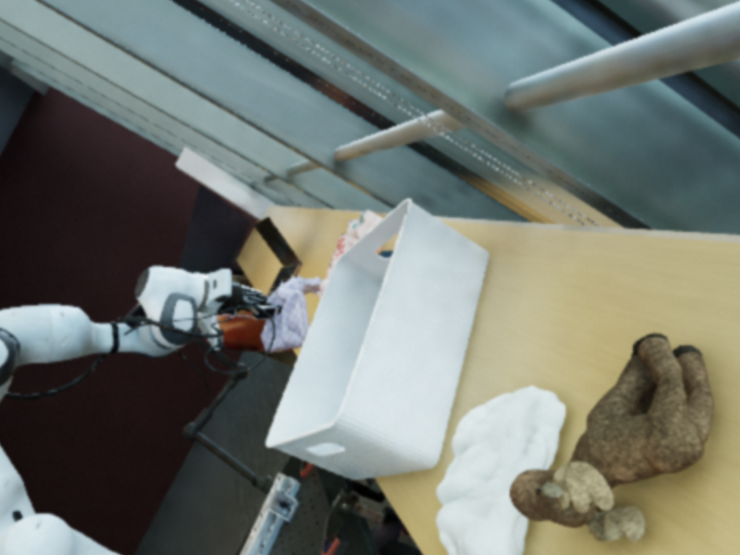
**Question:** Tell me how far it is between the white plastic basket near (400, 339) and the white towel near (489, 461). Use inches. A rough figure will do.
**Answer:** 9 inches

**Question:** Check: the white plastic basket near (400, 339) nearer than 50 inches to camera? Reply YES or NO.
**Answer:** YES

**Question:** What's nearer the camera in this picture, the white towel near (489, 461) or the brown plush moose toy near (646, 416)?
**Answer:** the brown plush moose toy

